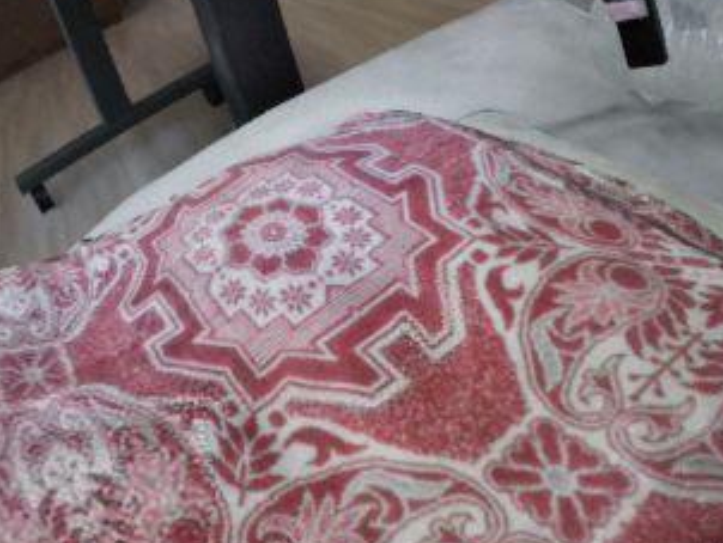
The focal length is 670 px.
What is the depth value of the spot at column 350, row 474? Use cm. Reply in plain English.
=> Estimated at 21.3 cm.
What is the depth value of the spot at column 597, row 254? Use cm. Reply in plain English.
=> 25.0 cm or so.
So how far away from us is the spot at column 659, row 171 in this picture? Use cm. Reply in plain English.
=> Roughly 44.0 cm.
